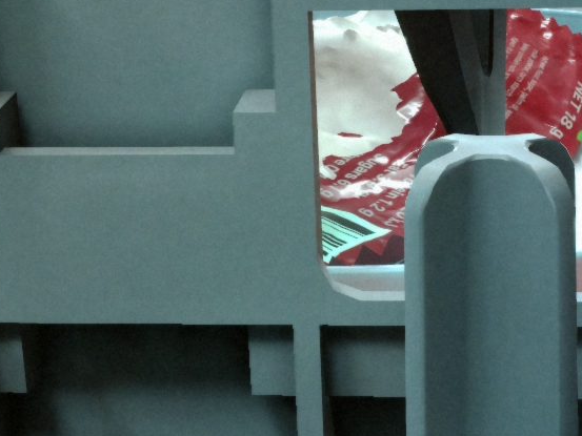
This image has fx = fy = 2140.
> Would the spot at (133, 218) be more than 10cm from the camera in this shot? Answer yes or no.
Yes.
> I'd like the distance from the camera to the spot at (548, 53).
44.4cm.
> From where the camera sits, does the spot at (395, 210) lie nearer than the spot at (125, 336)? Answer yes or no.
No.
